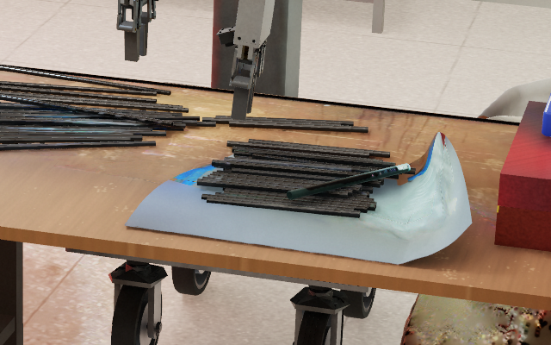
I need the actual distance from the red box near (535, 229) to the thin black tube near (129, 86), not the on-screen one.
around 0.90 m

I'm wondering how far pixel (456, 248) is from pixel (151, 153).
around 0.57 m

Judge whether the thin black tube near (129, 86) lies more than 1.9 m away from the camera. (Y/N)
Y

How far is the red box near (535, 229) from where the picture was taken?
around 3.01 m

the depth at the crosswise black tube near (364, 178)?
around 3.19 m

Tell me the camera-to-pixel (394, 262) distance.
around 2.95 m

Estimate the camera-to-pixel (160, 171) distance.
around 3.26 m

